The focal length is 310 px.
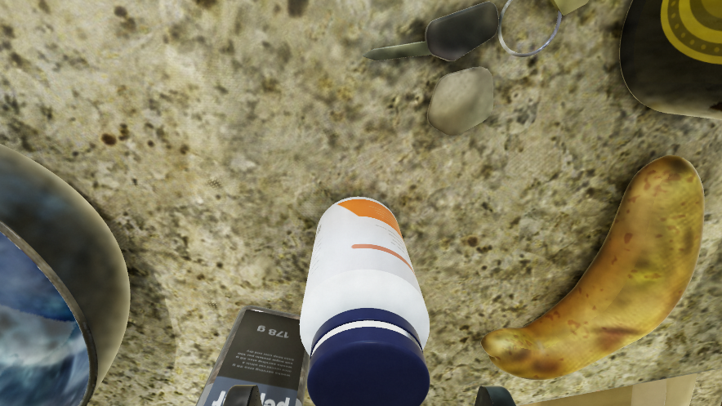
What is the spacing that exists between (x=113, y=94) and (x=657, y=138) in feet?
0.946

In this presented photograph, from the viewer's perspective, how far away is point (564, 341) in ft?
0.651

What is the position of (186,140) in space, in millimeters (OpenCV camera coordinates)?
(-95, -34, 166)

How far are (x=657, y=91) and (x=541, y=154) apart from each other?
51 millimetres

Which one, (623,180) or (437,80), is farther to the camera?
(623,180)

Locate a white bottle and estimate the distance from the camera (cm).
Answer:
[349, 264], 11.5 cm

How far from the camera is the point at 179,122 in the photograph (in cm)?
16.3

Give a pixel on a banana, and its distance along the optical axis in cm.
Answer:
(601,314), 18.9 cm

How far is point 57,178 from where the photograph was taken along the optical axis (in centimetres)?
14.9

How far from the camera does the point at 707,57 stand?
0.403 feet

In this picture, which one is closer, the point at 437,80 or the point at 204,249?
the point at 437,80

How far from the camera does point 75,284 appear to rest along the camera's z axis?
0.410 ft

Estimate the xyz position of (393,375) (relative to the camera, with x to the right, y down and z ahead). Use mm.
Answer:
(9, 52, 92)

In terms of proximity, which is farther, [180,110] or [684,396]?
[684,396]

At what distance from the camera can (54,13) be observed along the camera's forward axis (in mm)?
142

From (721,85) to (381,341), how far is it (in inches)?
6.13

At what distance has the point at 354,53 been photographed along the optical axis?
155 mm

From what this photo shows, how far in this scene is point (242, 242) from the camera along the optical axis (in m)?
0.191

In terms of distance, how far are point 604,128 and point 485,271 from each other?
103mm
